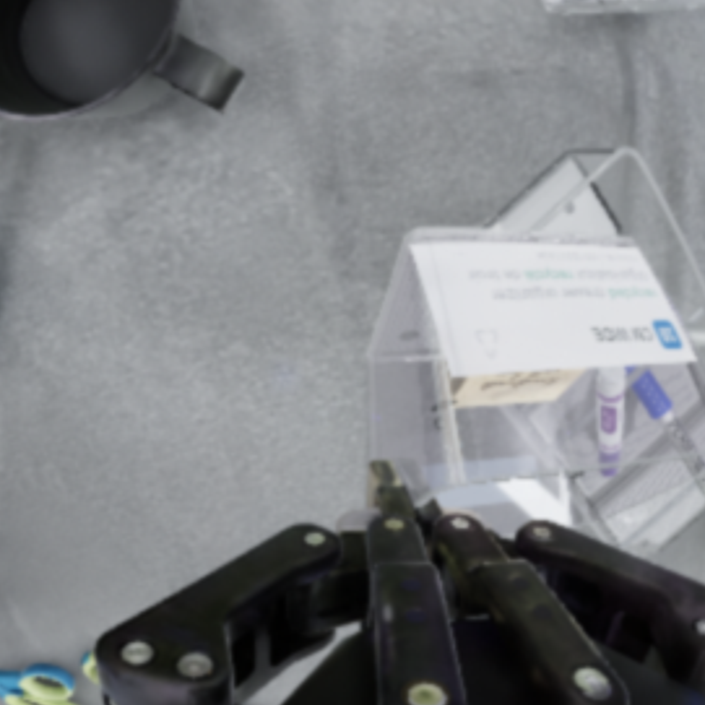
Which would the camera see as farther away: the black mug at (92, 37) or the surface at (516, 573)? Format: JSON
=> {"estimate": "black mug at (92, 37)"}
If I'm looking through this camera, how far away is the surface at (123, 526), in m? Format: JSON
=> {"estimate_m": 0.330}
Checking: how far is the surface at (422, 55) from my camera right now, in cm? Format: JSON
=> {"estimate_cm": 25.9}
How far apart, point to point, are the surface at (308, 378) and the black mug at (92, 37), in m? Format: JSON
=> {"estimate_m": 0.203}
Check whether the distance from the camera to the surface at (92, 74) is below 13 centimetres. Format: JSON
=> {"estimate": false}
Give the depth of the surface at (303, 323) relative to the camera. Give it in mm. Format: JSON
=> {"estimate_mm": 302}
